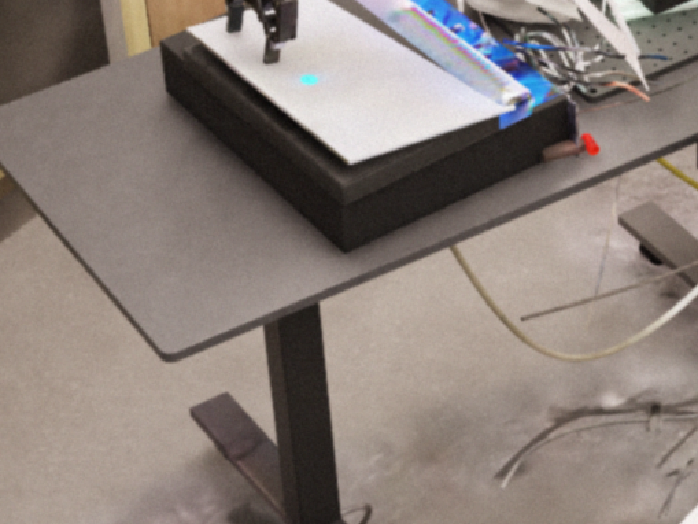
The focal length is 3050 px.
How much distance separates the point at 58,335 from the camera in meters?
4.967

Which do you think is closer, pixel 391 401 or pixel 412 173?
pixel 412 173

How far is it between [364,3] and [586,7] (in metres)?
0.298

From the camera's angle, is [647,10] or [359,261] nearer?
[359,261]

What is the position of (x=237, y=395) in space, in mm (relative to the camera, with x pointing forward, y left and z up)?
(4819, 175, -211)

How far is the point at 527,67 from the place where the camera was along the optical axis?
401.3cm

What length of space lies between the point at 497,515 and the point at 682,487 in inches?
11.12

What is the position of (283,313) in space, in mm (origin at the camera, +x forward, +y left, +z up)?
(3813, 82, -64)

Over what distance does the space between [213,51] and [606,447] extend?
1.049m

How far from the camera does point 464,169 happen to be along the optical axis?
12.848 feet

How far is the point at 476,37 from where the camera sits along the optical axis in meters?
4.074

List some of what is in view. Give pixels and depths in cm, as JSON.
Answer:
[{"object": "laptop", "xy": [332, 110], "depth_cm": 386.9}]

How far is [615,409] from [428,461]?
1.007 feet

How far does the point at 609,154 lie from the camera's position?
400.5 centimetres

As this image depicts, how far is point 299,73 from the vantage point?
394.3 centimetres

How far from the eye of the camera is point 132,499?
15.260 ft

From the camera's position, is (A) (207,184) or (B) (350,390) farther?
(B) (350,390)

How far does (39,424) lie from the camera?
15.751ft
